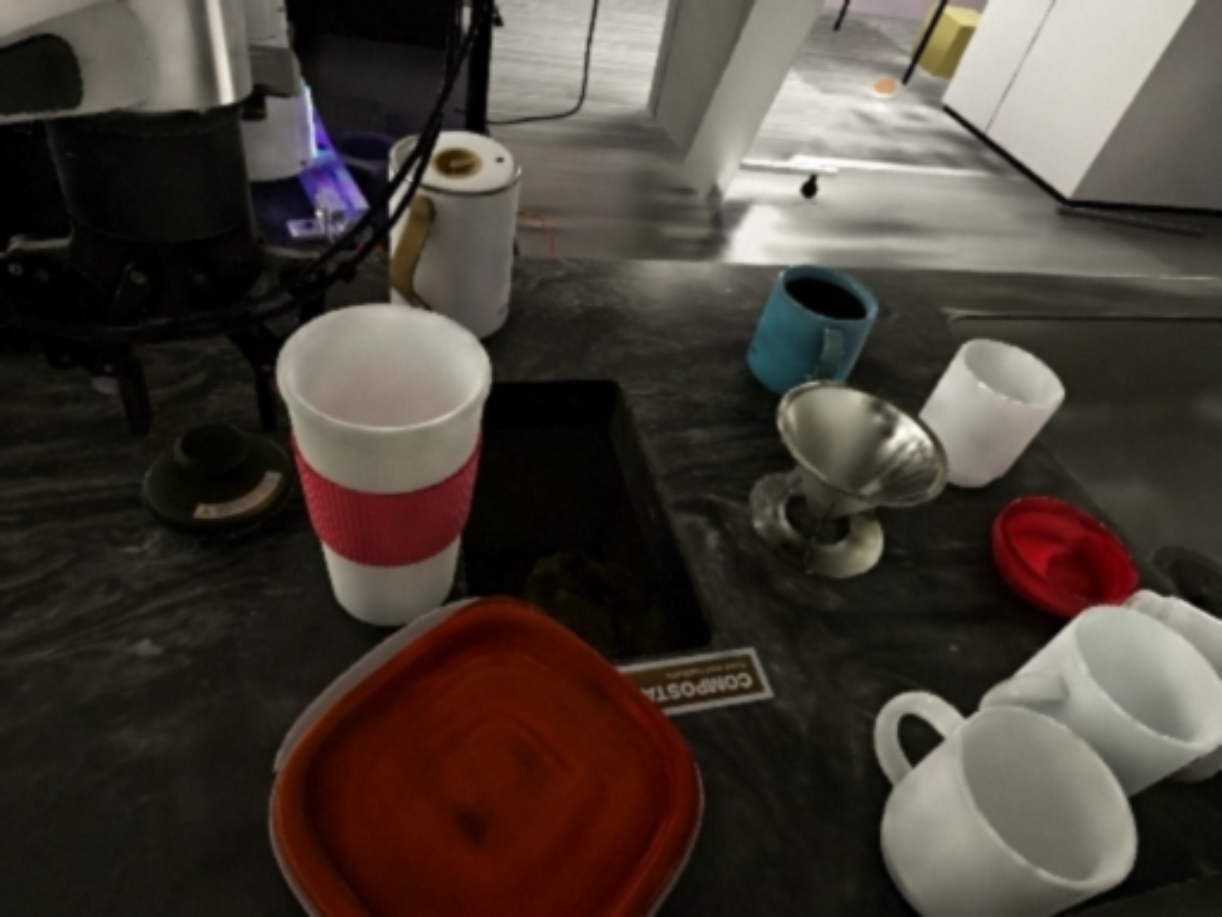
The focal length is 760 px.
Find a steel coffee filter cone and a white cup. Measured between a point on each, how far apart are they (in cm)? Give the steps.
Steel coffee filter cone: at (846, 454), depth ≈ 52.6 cm
White cup: at (335, 376), depth ≈ 36.5 cm
Offset in the image plane ≈ 29.8 cm
Depth offset = 52.6 − 36.5 = 16.1 cm
Distance = √(offset in the image plane² + depth offset²) = √(29.8² + 16.1²) = 33.9 cm
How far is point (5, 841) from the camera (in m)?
0.318
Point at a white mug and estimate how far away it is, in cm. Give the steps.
Location: (982, 395)
Edge pixels: (943, 379), (1025, 446)
Apparent size = √((1025 − 943)² + (446 − 379)²) = 106 px
True size ≈ 7.6 cm
Depth = focal length × true size ÷ apparent size = 760 × 7.6 ÷ 106 = 54.5 cm
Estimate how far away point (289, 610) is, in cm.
41.6
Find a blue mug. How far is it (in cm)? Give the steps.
Location: (841, 309)
Edge pixels: (764, 312), (858, 355)
Apparent size = √((858 − 764)² + (355 − 312)²) = 103 px
True size ≈ 8.2 cm
Depth = focal length × true size ÷ apparent size = 760 × 8.2 ÷ 103 = 60.5 cm
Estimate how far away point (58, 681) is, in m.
0.368
